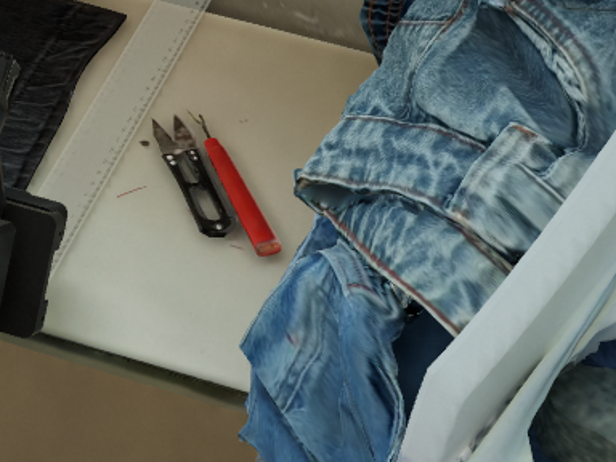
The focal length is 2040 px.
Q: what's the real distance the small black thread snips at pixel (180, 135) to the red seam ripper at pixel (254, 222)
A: 3.6 in.
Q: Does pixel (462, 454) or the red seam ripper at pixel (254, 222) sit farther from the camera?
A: The red seam ripper at pixel (254, 222).
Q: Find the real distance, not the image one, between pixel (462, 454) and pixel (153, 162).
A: 16.9 in.
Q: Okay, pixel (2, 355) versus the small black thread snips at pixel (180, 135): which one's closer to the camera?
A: The small black thread snips at pixel (180, 135).
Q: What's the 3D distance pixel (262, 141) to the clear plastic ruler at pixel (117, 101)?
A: 3.6 in.
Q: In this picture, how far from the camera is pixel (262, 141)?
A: 48.2 in.
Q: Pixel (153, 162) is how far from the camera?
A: 47.4 in.
